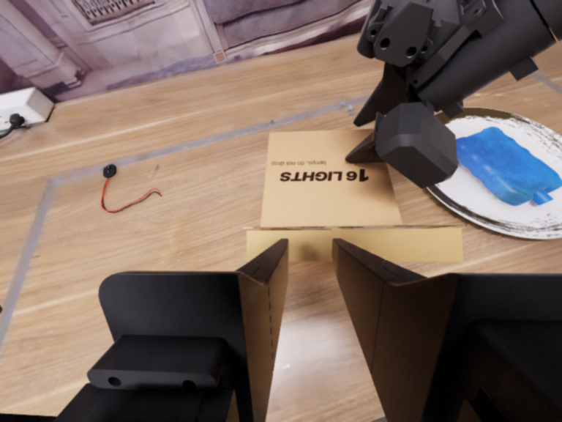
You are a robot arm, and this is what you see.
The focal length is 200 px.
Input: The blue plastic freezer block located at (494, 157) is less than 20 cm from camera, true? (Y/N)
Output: N
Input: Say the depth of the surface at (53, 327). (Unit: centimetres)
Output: 26.8 cm
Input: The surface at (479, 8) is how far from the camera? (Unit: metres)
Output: 0.122 m
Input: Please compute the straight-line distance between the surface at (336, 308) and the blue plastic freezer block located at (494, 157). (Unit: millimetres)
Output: 337 mm
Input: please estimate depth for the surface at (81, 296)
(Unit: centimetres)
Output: 28.4 cm
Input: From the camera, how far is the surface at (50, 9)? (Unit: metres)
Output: 0.382 m
